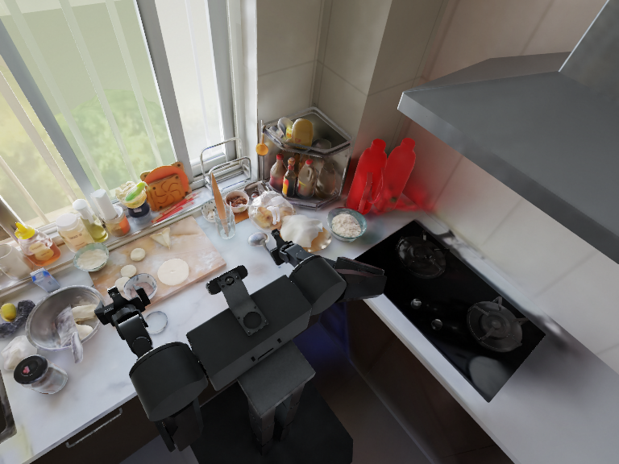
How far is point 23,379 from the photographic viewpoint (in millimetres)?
1003

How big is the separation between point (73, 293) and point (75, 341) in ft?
0.718

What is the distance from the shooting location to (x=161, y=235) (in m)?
1.491

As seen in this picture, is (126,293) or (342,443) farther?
(342,443)

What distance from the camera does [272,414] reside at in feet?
3.028

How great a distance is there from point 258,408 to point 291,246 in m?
0.656

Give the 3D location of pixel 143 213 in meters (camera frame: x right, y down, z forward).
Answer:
(-0.709, -0.081, 1.470)

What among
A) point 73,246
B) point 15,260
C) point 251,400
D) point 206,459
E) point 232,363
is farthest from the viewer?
point 206,459

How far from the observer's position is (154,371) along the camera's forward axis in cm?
67.7

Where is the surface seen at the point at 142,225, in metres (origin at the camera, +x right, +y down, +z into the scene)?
(-0.735, -0.030, 1.518)

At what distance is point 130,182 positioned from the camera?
1426 millimetres

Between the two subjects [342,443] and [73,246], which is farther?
[342,443]

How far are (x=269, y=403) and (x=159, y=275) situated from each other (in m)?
0.842

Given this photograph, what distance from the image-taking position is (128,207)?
1.431 metres

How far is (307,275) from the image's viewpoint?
0.857 m

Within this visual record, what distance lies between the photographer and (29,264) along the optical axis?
131.6cm

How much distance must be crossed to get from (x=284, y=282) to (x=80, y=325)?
0.902m
